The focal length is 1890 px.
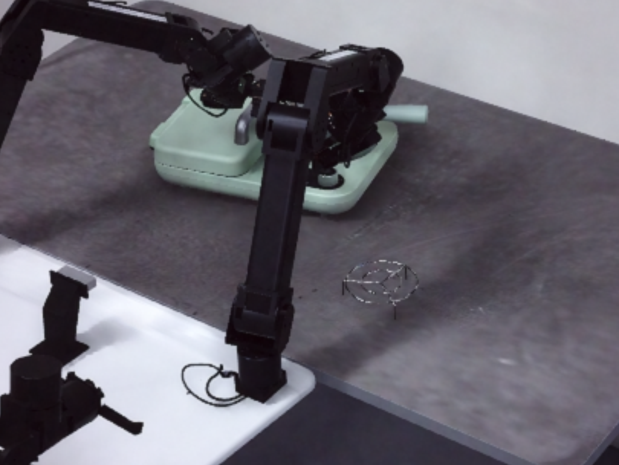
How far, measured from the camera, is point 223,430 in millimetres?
2627

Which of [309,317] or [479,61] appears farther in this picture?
[479,61]

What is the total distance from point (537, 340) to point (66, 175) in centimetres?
90.1

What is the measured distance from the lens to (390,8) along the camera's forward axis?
3393 millimetres

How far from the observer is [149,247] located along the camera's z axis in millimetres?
3021

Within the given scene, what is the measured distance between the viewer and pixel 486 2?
325.1 centimetres

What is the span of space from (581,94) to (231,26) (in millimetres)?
752

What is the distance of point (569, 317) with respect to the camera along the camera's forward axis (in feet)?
9.233

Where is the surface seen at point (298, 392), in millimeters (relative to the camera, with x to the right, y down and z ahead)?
(-15, 228, 2700)

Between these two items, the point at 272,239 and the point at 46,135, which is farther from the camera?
the point at 46,135

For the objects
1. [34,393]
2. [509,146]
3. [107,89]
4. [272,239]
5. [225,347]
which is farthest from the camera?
[107,89]

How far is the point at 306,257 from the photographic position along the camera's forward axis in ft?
9.763

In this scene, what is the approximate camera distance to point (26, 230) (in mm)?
3078

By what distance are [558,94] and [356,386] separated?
0.800m

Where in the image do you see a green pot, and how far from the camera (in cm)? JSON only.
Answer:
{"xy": [404, 110], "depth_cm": 310.1}

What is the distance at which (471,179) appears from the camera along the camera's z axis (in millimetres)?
3141

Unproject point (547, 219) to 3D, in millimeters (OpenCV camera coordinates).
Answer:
(383, -21, 3033)

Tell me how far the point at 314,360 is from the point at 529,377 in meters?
0.314
